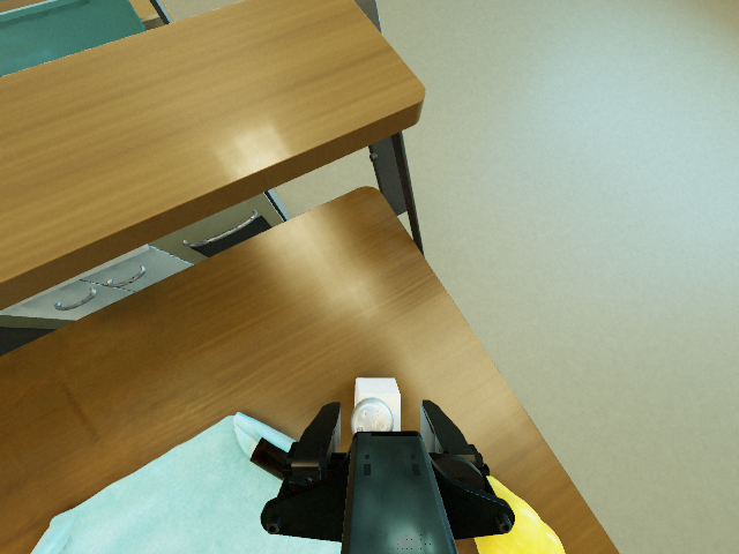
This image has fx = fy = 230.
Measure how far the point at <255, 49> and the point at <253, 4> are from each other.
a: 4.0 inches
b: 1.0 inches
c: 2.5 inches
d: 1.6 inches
d
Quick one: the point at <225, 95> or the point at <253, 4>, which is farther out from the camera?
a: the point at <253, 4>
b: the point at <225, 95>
a
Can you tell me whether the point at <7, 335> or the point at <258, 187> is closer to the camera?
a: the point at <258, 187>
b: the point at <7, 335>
a
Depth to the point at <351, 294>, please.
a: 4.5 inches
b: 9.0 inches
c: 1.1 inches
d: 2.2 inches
b
